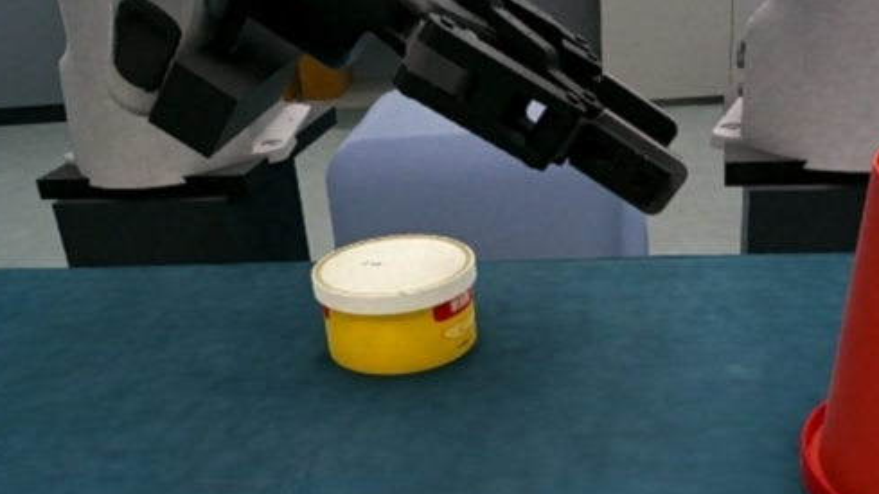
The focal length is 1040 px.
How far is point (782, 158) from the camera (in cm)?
64.9
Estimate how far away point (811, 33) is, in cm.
62.3
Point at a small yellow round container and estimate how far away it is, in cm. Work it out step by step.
Position in the image: (399, 342)
Endpoints: (329, 343), (474, 325)
Size in pixels = sqrt((474 - 329)^2 + (343 - 325)^2) = 146 px
True size: about 6.7 cm
Depth = focal length * true size / size in pixels = 1040 * 6.7 / 146 = 47.7 cm
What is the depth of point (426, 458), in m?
0.400
